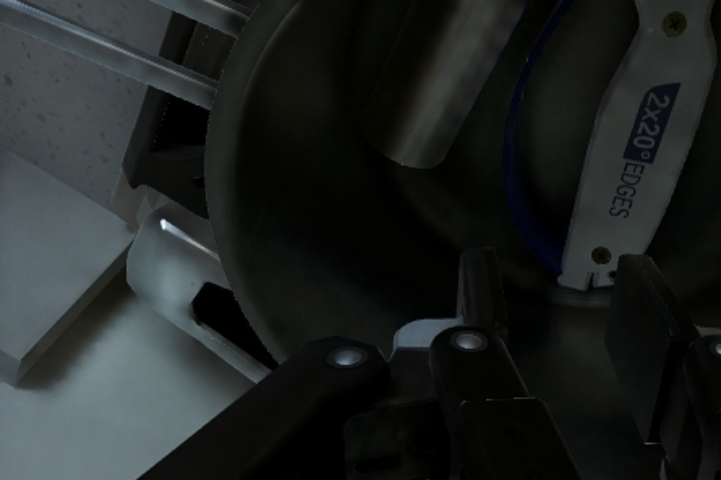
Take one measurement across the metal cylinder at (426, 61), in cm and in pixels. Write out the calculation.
Actual size ≈ 3.0 cm
Endpoints: (393, 44), (480, 90)
Apparent size = √((480 - 393)² + (90 - 44)²) = 98 px
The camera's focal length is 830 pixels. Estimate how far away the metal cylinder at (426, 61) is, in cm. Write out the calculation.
Distance = focal length · actual size / apparent size = 830 · 3.0 / 98 = 25.4 cm
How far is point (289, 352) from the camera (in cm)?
23.8
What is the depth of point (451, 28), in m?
0.239
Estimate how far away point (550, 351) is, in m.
0.293
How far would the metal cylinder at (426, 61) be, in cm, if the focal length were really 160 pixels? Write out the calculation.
Distance = focal length · actual size / apparent size = 160 · 3.0 / 98 = 4.9 cm
